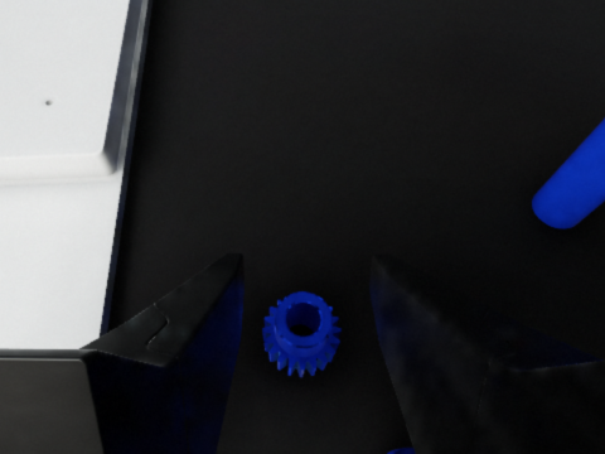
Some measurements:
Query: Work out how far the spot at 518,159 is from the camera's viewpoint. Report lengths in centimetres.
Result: 17.5
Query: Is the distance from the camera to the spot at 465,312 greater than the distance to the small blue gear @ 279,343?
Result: no
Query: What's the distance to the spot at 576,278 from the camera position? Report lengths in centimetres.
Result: 15.3
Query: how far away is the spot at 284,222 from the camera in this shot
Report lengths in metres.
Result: 0.158
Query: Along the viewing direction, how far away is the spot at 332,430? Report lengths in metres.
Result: 0.127
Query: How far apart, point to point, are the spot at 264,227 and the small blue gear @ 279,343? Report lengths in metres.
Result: 0.045
